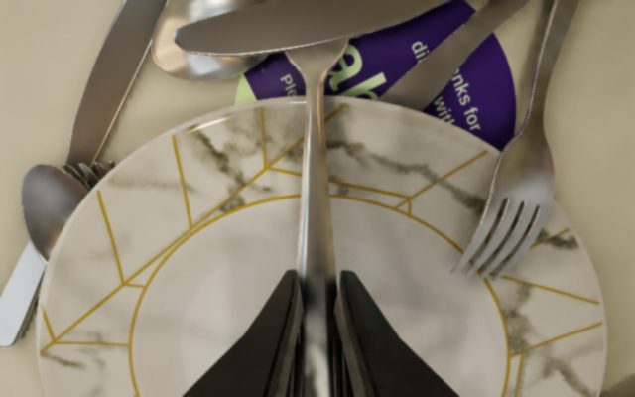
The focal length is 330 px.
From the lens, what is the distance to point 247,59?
0.119 metres

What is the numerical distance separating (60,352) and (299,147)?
5.63 inches

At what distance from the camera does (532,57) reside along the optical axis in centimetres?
13.1

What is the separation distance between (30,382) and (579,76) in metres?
0.307

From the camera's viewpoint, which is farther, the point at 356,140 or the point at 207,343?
the point at 207,343

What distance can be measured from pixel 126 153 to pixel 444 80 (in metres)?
0.139

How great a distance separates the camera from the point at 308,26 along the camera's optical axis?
0.113 metres

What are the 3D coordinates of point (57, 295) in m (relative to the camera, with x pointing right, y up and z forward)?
(-0.111, -0.041, 0.139)

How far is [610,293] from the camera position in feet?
0.515

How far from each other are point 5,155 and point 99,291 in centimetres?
7.5

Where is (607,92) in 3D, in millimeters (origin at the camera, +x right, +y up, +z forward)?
(119, 43, 134)

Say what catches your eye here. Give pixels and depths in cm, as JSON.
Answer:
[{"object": "silver knife", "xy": [452, 57], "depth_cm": 12.9}, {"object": "silver fork", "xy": [319, 360], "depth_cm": 8.9}]

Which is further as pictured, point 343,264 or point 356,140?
point 343,264

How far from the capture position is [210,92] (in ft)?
0.451

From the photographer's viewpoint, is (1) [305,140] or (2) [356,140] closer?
(1) [305,140]

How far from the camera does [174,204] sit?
0.433ft

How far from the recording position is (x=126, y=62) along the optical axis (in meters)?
0.133

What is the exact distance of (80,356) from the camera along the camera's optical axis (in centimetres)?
15.0
